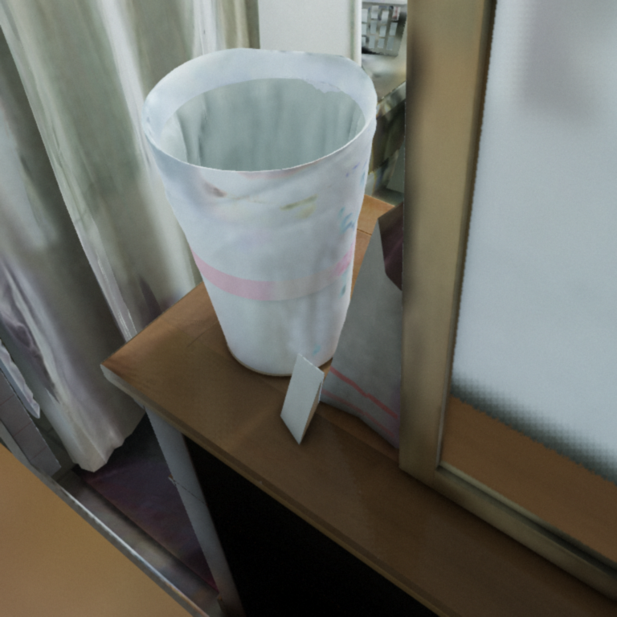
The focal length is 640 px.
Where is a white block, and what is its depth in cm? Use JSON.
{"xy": [304, 375], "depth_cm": 69.3}
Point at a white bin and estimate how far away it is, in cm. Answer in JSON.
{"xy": [236, 156], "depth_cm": 76.9}
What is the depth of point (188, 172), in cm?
57.4
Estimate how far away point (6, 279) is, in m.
1.173
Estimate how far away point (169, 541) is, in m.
1.591
